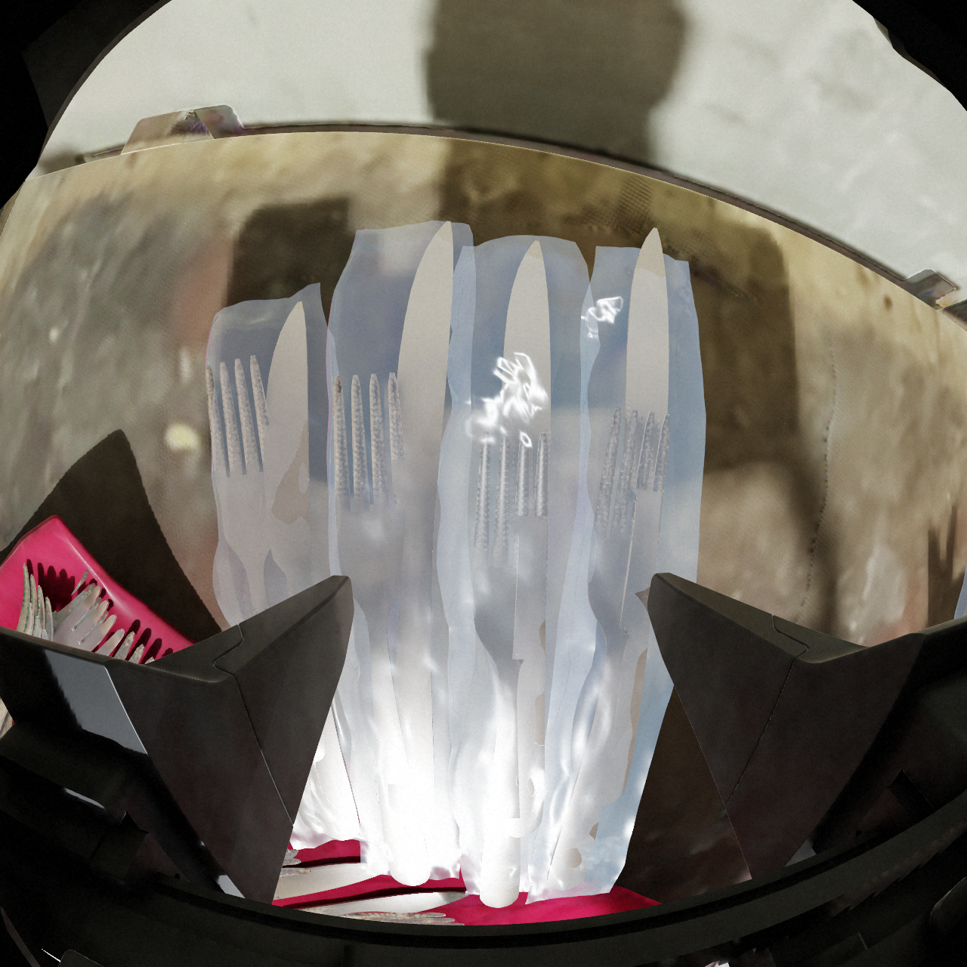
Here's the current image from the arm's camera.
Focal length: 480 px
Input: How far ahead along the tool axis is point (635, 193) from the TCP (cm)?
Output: Still 6.7cm.
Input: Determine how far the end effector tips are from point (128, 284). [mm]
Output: It's 174mm.
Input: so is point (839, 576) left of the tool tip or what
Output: no
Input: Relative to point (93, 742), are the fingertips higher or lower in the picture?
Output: In the picture, the fingertips appear higher than point (93, 742).
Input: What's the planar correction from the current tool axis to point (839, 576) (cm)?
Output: It's 13.3cm right and 1.8cm down in the gripper's frame.
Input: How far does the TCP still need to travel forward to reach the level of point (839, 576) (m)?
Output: It's 0.028m.
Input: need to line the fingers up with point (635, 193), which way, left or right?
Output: I'd say right.
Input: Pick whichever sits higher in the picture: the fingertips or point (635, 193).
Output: In the picture, point (635, 193) appears higher than the fingertips.
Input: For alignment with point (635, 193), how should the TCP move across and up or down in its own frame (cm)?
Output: Move the gripper 5.1cm right and 11.6cm up.
